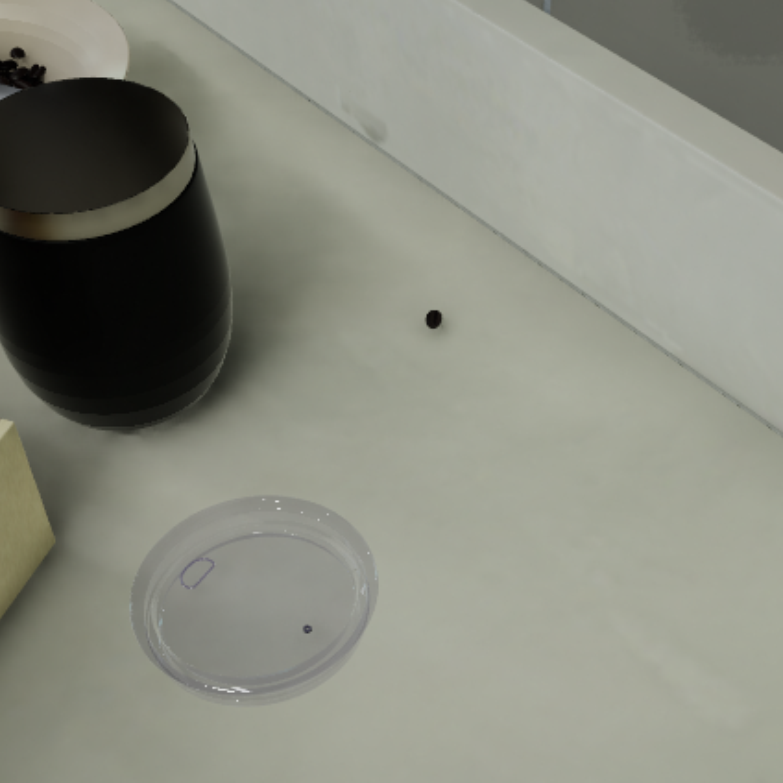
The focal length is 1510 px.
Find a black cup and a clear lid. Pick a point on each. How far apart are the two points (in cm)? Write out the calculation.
Black cup: pixel (37, 194), depth ≈ 56.1 cm
Clear lid: pixel (305, 582), depth ≈ 51.7 cm
Gap across the image ≈ 17.6 cm
Depth gap = 56.1 − 51.7 = 4.4 cm
Total distance = √(gap across the image² + depth gap²) = √(17.6² + 4.4²) = 18.1 cm
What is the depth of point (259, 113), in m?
0.712
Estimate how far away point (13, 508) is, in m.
0.500
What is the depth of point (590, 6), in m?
0.570
